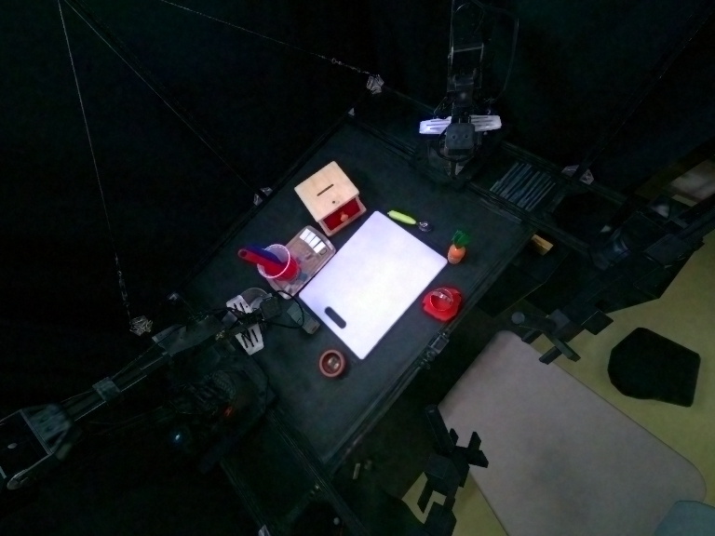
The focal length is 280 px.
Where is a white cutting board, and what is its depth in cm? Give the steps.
Pixel: (392, 280)
Opposite edges: (329, 328), (411, 234)
Size in pixels = √((411 − 329)² + (328 − 234)²) = 125 px
Physical size ≈ 36.2 cm
Depth = focal length × physical size / size in pixels = 280 × 36.2 / 125 = 81.1 cm
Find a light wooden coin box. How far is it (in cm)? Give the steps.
Pixel: (335, 203)
Opposite edges: (314, 173), (349, 223)
Size in pixels = √((349 − 314)² + (223 − 173)²) = 61 px
Physical size ≈ 18.3 cm
Depth = focal length × physical size / size in pixels = 280 × 18.3 / 61 = 84.0 cm
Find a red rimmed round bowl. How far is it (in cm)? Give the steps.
Pixel: (335, 367)
Opposite edges: (332, 349), (332, 376)
Size in pixels = 376 − 349 = 27 px
Physical size ≈ 6.7 cm
Depth = focal length × physical size / size in pixels = 280 × 6.7 / 27 = 69.5 cm
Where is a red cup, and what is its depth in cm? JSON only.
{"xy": [291, 271], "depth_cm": 80.2}
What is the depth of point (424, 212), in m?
0.85
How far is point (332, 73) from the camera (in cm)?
90.5
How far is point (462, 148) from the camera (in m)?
0.48
